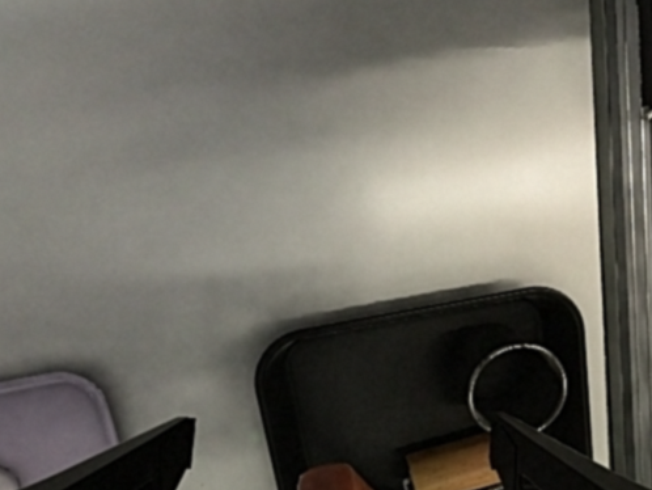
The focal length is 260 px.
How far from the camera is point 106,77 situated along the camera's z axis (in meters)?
0.187

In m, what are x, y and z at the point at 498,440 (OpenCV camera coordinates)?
(0.052, 0.057, 0.073)

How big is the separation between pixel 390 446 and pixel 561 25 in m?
0.354

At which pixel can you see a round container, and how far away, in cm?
(540, 396), 18.1 cm

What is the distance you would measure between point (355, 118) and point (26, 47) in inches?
8.81

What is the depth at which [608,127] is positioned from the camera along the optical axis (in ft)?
0.573

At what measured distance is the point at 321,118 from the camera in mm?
181

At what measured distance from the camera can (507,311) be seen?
0.638 feet

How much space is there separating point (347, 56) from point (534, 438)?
21.7 centimetres

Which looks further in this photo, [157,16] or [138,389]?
[138,389]

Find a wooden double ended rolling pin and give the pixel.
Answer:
(428,471)

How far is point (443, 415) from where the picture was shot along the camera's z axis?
213mm

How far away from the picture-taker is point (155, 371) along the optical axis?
22.2cm

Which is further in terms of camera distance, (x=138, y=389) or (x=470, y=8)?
(x=138, y=389)

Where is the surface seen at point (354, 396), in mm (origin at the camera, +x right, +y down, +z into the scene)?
(26, 122, 214)

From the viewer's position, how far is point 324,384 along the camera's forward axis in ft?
0.703

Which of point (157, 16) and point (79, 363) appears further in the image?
point (79, 363)

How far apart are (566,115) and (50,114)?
37.1 cm

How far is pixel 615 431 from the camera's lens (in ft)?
0.735
